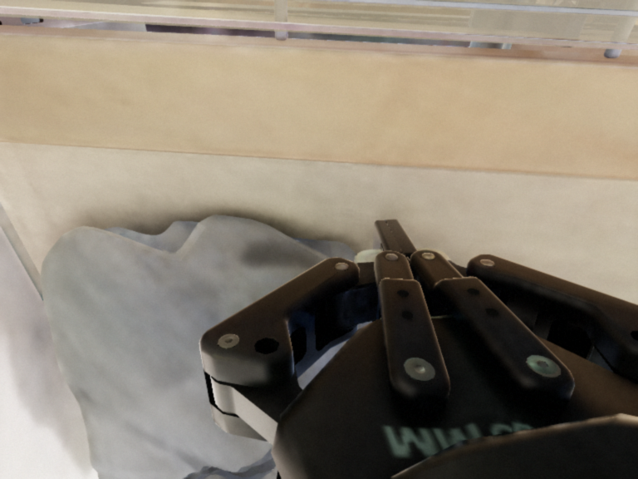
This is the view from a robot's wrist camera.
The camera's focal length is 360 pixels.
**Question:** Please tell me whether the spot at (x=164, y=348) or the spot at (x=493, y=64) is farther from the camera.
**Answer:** spot at (x=164, y=348)

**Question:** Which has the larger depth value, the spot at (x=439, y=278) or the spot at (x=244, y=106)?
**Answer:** spot at (x=244, y=106)

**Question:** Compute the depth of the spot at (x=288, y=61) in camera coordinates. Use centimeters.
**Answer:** 14.5

